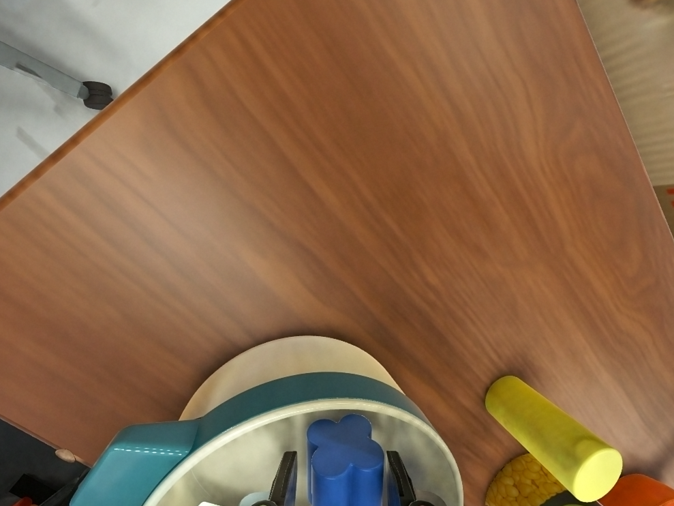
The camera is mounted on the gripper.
1. Can you measure the spot at pixel (81, 70) to the chair located at (92, 94)?
A: 7 inches B: 4 inches
B
2. Is the yellow cylinder located at (587, 460) nearer than 3 inches to the camera or not?
A: Yes B: No
B
3. The yellow cylinder located at (587, 460) from the blue block located at (348, 454), distance?
A: 4 inches B: 3 inches
A
4. From this vantage point, how far off is the chair located at (92, 94)?
A: 18 inches B: 57 inches C: 26 inches D: 39 inches
C
5. If you stretched a string from the spot at pixel (106, 272) straight to the spot at pixel (443, 292), how long would it be?
A: 7 inches B: 12 inches C: 23 inches
A
